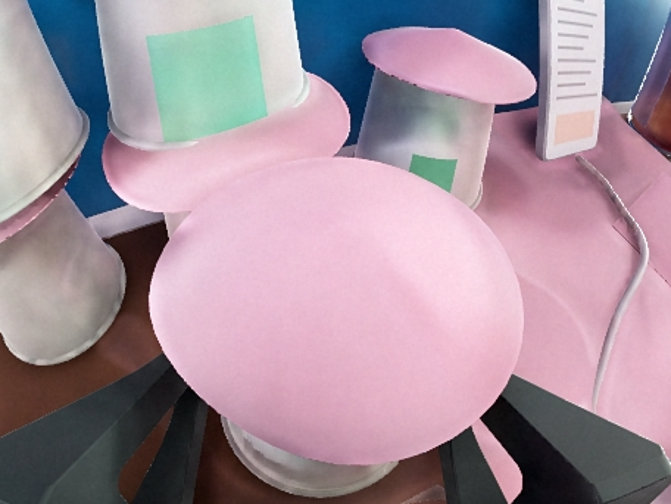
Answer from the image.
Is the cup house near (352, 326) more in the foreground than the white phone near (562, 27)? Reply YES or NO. YES
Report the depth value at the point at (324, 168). 9.3cm
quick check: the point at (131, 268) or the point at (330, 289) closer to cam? the point at (330, 289)
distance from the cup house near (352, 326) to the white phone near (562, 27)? 23.1cm
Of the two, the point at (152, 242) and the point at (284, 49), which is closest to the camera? the point at (284, 49)
